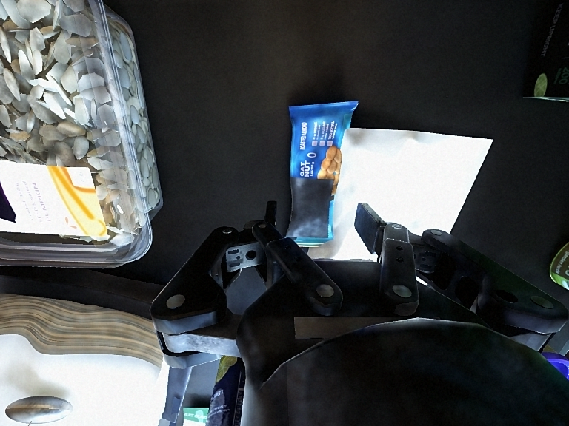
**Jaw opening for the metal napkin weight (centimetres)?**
Looks like 2.3 centimetres.

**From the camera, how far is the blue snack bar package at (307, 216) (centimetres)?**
Around 21.6 centimetres.

